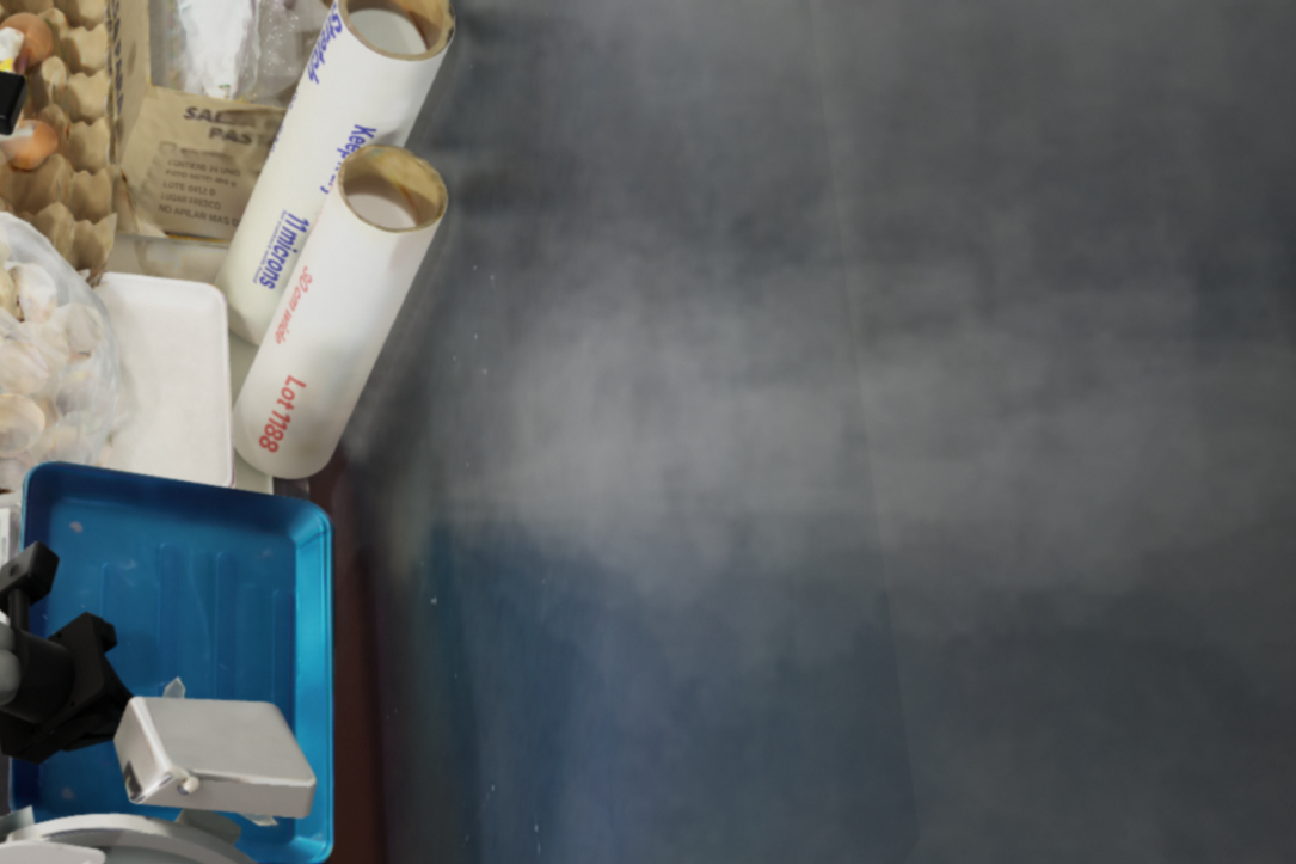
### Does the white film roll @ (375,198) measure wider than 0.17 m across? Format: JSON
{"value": false}

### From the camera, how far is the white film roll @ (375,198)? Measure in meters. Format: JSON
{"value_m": 4.35}

